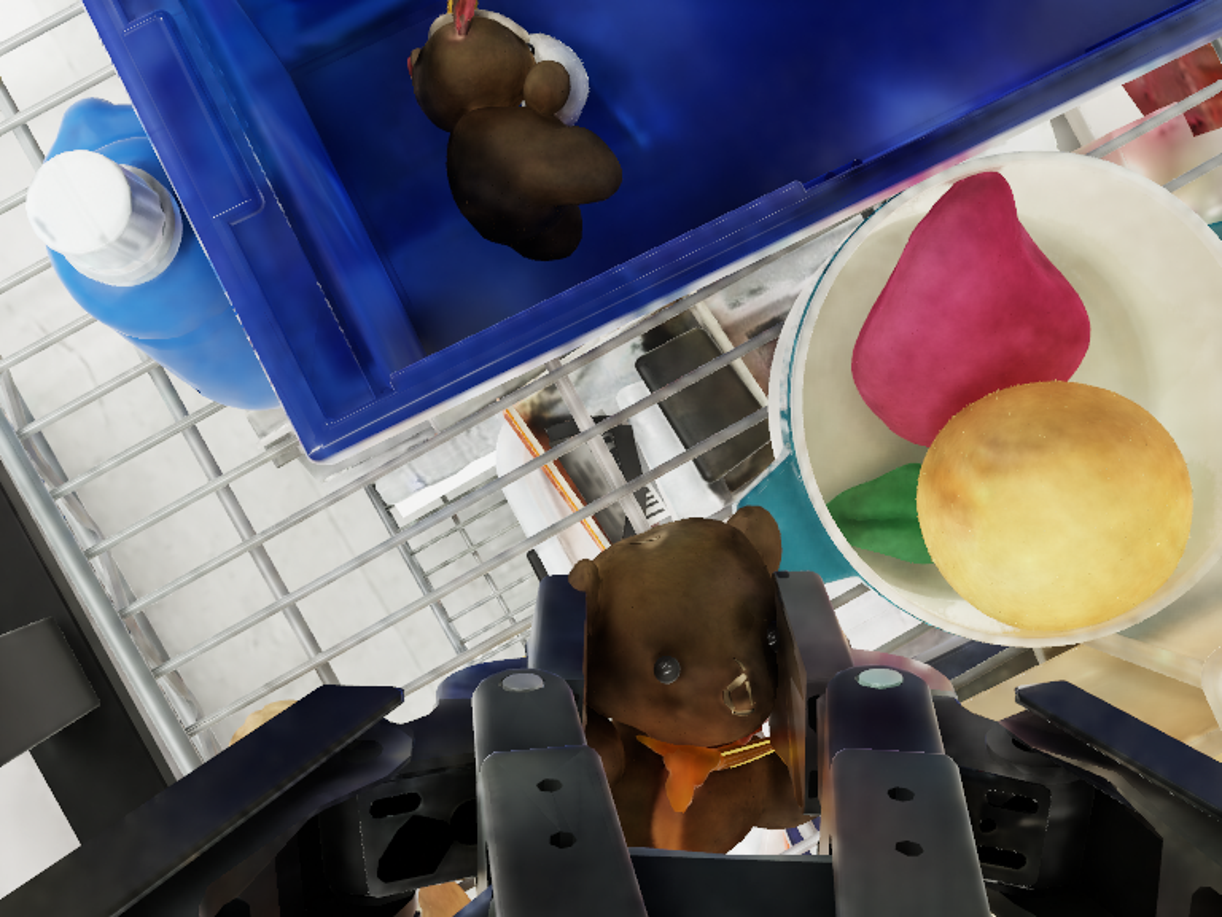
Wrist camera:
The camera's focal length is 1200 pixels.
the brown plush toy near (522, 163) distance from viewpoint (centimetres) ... 30.5
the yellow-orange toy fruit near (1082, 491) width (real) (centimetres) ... 6.4
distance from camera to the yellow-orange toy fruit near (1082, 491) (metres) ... 0.280
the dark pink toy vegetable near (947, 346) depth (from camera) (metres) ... 0.309
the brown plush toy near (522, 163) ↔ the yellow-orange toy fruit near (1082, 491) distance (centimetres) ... 15.8
